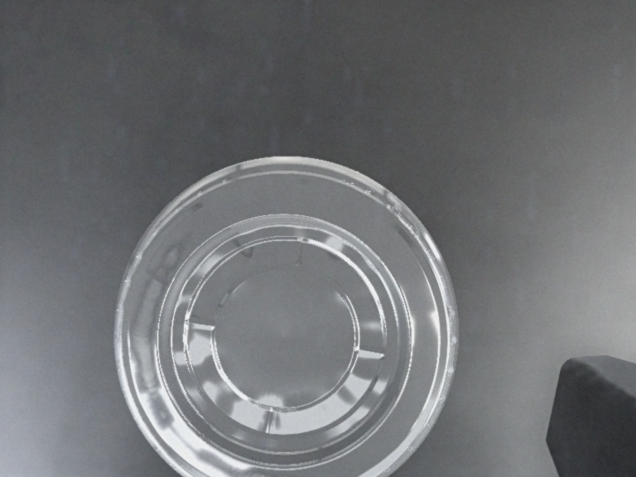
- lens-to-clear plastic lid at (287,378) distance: 3.8 inches.
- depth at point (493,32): 4.0 inches.
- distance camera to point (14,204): 4.0 inches.
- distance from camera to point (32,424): 4.0 inches.
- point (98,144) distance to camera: 4.0 inches.
